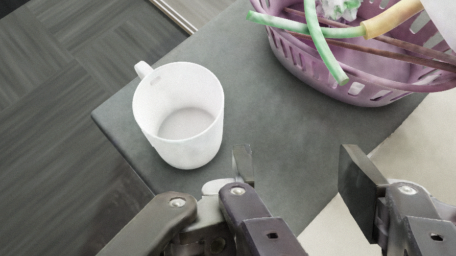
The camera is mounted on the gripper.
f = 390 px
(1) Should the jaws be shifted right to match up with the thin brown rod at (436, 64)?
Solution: yes
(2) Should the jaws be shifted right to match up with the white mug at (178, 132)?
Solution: no
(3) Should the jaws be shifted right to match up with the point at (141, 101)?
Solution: no
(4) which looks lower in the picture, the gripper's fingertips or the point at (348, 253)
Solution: the point at (348, 253)
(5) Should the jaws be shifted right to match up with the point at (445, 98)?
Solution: yes
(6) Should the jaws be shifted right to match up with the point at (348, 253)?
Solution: yes
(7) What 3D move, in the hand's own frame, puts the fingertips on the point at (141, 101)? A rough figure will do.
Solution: left: 0.10 m / down: 0.02 m / forward: 0.17 m
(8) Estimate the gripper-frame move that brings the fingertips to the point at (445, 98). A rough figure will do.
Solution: right: 0.20 m / down: 0.04 m / forward: 0.23 m
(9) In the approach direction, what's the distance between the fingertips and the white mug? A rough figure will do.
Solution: 0.21 m
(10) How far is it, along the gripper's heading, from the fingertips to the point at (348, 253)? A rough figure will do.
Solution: 0.13 m
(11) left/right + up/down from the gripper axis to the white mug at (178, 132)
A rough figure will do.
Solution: left: 0.07 m / down: 0.07 m
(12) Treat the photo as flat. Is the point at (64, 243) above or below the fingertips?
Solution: below
